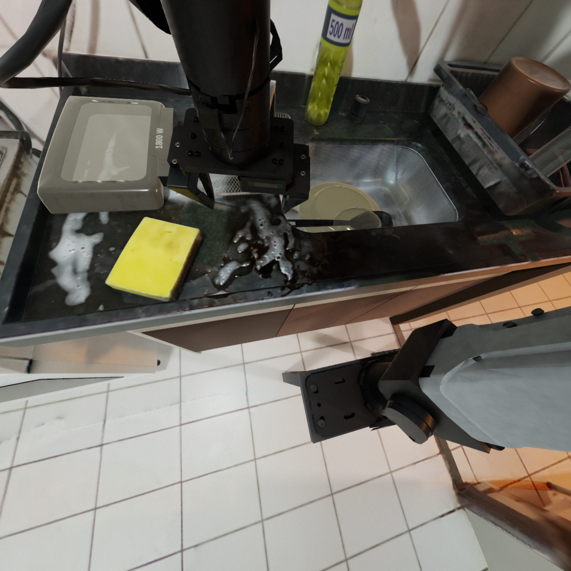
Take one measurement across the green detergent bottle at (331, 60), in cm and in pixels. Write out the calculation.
True size: about 5.6 cm
Endpoints: (316, 57), (343, 63)
Size in pixels = sqrt((343 - 316)^2 + (63 - 57)^2) = 28 px
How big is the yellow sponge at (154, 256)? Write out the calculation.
True size: about 11.8 cm
Endpoints: (138, 295), (170, 222)
Size in pixels = sqrt((170 - 138)^2 + (295 - 222)^2) = 80 px
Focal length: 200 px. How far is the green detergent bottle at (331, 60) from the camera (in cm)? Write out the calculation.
Depth = focal length * true size / size in pixels = 200 * 5.6 / 28 = 40.0 cm
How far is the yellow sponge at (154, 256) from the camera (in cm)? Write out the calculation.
Depth = focal length * true size / size in pixels = 200 * 11.8 / 80 = 29.5 cm
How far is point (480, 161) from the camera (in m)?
0.451
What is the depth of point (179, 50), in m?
0.115
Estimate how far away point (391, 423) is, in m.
0.231
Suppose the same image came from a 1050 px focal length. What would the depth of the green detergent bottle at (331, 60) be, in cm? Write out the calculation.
Depth = focal length * true size / size in pixels = 1050 * 5.6 / 28 = 210.0 cm
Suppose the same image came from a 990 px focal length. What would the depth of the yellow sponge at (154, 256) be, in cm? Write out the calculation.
Depth = focal length * true size / size in pixels = 990 * 11.8 / 80 = 146.0 cm
